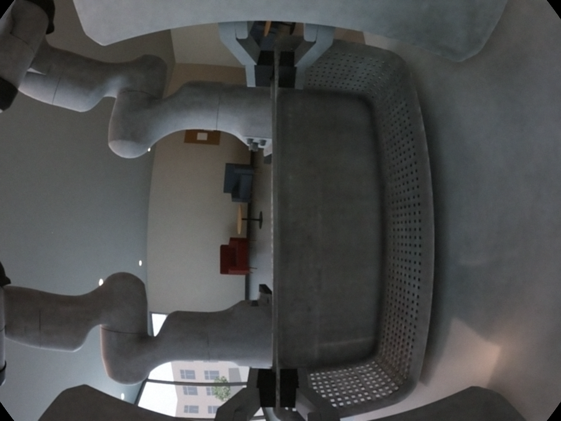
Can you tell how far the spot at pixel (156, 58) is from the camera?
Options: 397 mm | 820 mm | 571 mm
397 mm
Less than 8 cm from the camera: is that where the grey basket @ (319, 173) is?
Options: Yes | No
No
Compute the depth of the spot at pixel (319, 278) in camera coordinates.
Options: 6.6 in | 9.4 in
6.6 in
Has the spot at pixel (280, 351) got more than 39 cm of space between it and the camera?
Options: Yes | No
No
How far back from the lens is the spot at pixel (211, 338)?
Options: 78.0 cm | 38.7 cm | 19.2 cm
38.7 cm
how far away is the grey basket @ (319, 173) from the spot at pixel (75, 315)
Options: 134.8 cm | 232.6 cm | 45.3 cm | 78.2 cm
45.3 cm
